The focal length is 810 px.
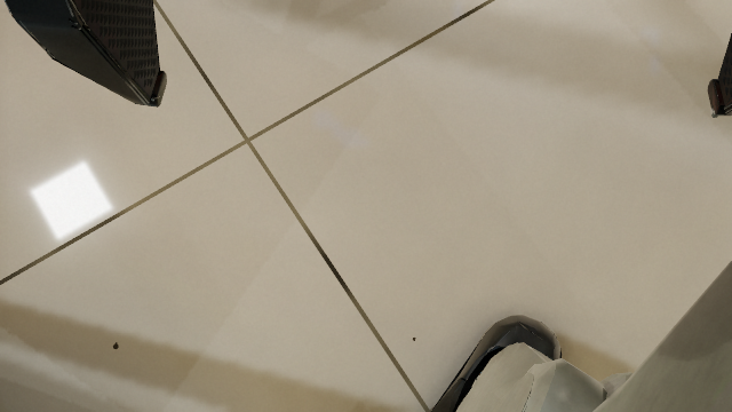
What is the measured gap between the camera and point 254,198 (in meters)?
0.632

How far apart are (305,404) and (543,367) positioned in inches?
14.40

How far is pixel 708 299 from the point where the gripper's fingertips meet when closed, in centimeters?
5.2

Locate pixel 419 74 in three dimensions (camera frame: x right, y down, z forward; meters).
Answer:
(0.044, -0.109, 0.672)

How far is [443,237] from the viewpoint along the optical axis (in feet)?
2.044

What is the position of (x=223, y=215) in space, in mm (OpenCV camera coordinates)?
(-110, 8, 626)

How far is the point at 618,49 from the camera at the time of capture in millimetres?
683

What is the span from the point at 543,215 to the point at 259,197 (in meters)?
0.223

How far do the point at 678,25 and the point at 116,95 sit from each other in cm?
47.8

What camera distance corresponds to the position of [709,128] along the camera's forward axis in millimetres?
659

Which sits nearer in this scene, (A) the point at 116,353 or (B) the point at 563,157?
(A) the point at 116,353

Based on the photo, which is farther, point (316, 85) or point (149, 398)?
point (316, 85)

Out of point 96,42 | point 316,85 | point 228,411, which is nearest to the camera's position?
point 96,42

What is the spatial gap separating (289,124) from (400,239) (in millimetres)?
132

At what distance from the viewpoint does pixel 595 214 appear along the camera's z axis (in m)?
0.631

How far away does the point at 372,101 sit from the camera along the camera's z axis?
663mm

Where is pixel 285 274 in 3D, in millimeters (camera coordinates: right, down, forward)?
(-61, 51, 611)

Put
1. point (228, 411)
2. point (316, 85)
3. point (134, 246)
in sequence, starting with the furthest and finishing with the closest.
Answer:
1. point (316, 85)
2. point (134, 246)
3. point (228, 411)

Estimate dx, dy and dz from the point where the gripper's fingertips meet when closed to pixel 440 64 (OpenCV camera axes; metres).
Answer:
(0.052, -0.103, 0.557)

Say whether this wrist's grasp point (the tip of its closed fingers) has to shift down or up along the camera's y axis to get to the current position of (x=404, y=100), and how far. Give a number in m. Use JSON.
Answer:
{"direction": "up", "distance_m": 0.072}

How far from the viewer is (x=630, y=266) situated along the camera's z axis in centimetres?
61.7

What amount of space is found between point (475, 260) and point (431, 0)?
0.235 meters

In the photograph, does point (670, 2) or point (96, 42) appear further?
point (670, 2)

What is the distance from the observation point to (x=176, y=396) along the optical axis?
57.8 cm

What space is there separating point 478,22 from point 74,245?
376 millimetres

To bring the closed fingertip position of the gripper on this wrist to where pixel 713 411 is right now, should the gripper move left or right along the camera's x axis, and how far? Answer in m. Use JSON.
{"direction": "right", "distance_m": 0.030}

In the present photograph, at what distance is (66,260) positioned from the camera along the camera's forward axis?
612mm
